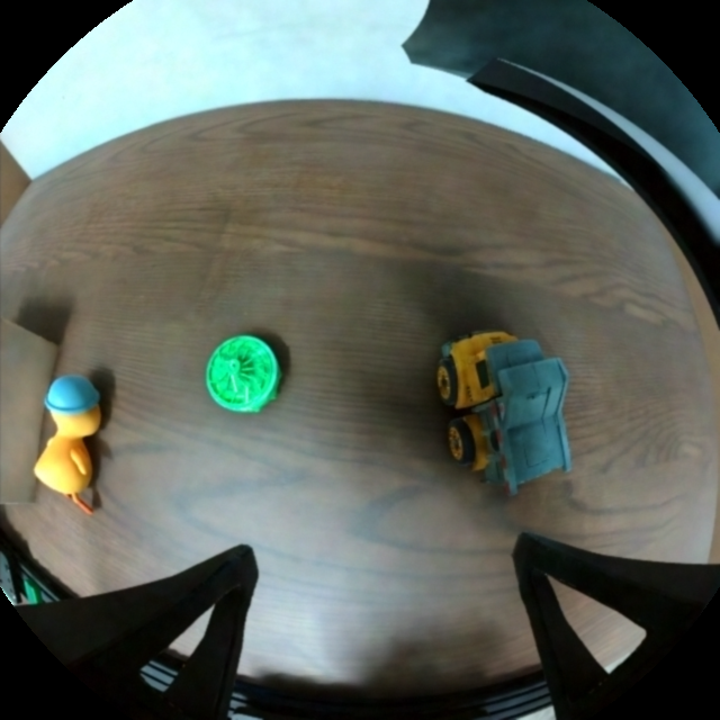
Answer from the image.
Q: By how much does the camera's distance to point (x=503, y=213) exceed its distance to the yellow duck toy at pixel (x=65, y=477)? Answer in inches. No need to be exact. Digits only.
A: 5
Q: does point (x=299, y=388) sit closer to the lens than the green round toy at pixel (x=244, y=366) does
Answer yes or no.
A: no
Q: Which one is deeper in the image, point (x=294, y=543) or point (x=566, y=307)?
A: point (x=566, y=307)
